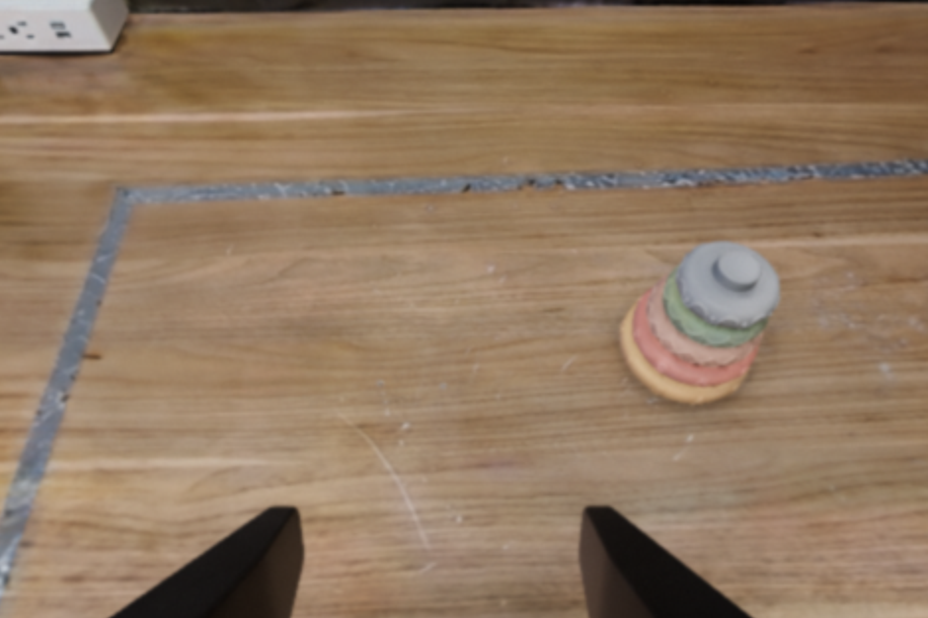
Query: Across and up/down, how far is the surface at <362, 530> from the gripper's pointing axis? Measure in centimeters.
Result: 6.0 left / 16.7 down
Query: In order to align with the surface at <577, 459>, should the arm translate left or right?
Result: right
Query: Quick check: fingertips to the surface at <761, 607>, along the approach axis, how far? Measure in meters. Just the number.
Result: 0.183
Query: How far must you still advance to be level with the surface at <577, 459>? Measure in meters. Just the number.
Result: 0.252
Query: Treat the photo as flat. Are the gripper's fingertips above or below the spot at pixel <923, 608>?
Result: above
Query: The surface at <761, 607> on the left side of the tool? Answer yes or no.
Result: no
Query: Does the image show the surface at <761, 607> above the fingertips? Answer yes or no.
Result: no
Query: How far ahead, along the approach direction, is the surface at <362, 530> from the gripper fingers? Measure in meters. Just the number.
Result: 0.216
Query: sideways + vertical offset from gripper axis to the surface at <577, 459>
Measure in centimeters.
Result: 8.1 right / 13.7 down
